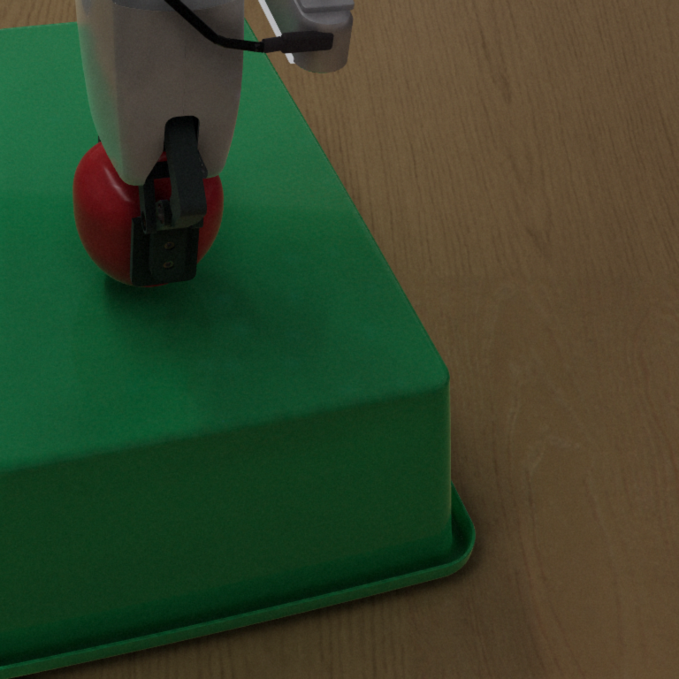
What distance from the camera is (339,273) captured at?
844 mm

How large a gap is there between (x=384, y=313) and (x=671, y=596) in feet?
0.752

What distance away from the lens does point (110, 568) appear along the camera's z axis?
0.780 meters

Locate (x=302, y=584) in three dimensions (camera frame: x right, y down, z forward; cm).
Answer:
(-1.9, 12.9, 83.8)

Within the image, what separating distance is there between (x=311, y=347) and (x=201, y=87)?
167 mm

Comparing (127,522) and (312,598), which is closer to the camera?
(127,522)

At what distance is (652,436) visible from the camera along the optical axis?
966mm

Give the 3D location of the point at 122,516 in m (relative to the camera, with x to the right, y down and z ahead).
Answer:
(-0.104, 0.085, 0.763)

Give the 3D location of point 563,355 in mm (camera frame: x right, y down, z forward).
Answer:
(142, 10, 1009)

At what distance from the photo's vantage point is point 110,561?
778mm

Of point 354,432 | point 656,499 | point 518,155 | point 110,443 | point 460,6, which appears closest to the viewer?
point 110,443

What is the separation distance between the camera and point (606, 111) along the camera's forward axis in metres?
1.214

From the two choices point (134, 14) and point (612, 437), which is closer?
point (134, 14)

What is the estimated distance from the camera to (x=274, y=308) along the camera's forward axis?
81.7 centimetres

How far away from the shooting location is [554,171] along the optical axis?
3.772 feet

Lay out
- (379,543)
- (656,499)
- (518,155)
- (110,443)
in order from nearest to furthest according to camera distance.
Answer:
(110,443) < (379,543) < (656,499) < (518,155)

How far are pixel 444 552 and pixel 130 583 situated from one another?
0.180 metres

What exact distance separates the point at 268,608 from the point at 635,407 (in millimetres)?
290

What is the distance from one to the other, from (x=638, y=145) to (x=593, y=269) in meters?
0.157

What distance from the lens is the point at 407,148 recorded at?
1149mm

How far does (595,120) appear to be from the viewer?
1.203 m

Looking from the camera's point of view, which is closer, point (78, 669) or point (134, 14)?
point (134, 14)

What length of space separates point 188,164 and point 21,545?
201 millimetres
